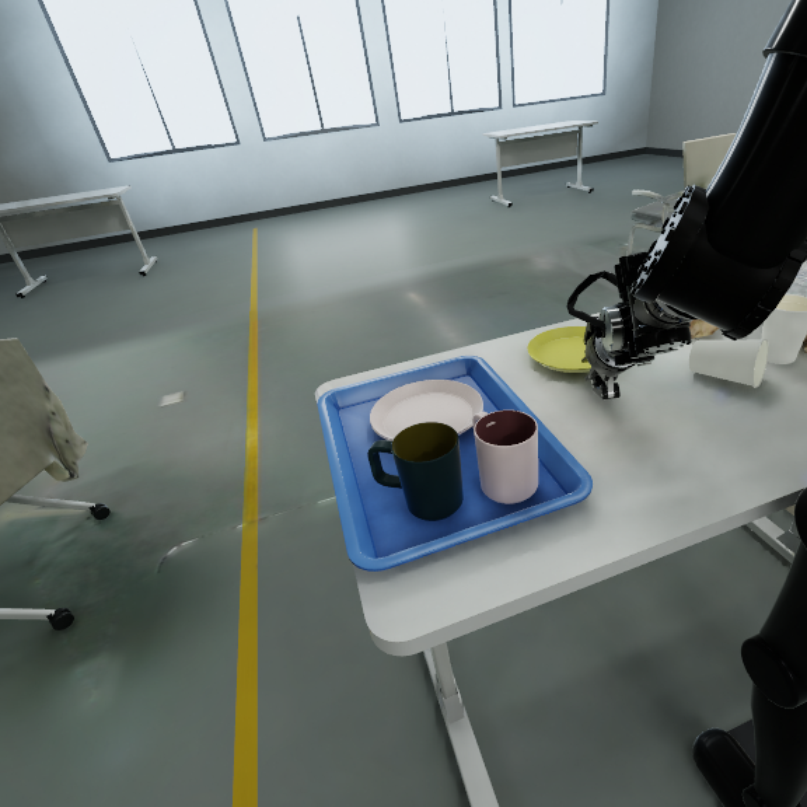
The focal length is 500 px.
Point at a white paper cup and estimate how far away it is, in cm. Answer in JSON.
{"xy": [719, 356], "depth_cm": 80.4}
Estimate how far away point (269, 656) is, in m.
1.312
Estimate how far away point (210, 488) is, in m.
1.938
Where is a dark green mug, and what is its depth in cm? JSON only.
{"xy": [414, 456], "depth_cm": 65.2}
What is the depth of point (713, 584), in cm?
135.4
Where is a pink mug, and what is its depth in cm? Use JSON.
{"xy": [503, 465], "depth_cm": 60.1}
